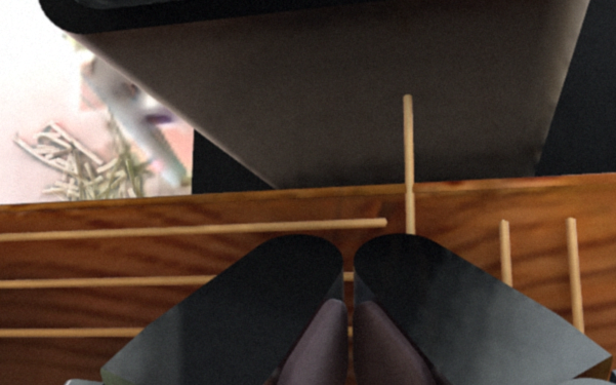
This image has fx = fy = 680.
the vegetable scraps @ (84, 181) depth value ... 41.9 inches
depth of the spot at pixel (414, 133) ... 9.9 inches
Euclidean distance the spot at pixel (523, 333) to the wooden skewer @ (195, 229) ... 3.9 inches
